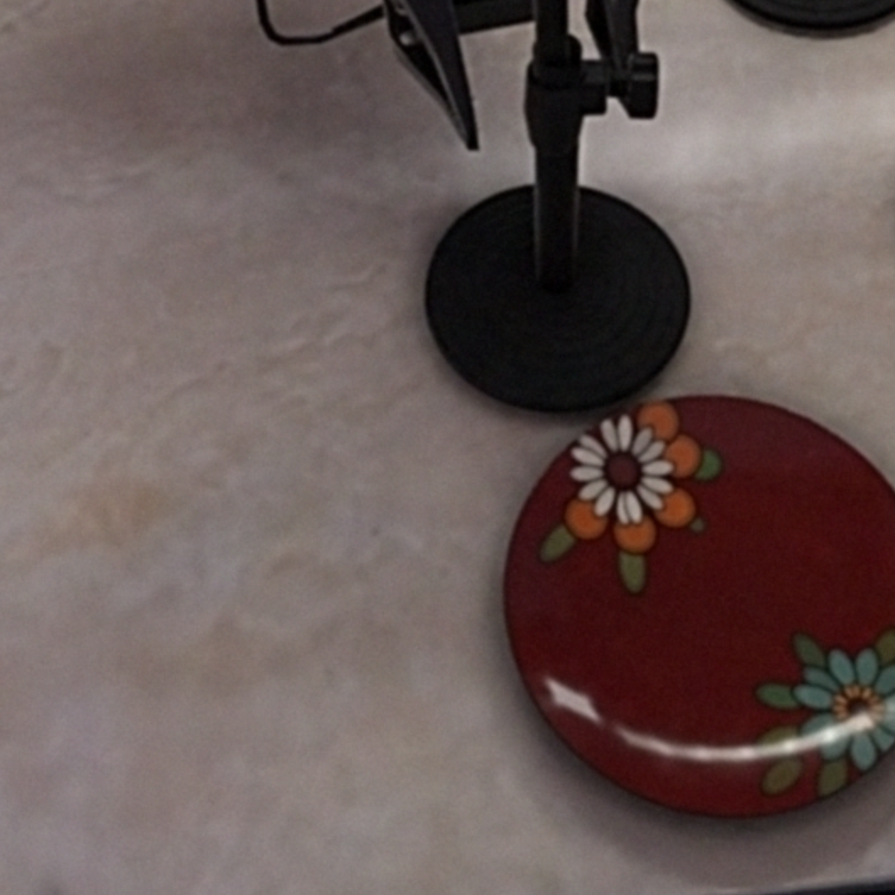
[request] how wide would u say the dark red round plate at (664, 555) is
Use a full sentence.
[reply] The true width of the dark red round plate at (664, 555) is 6.3 in.
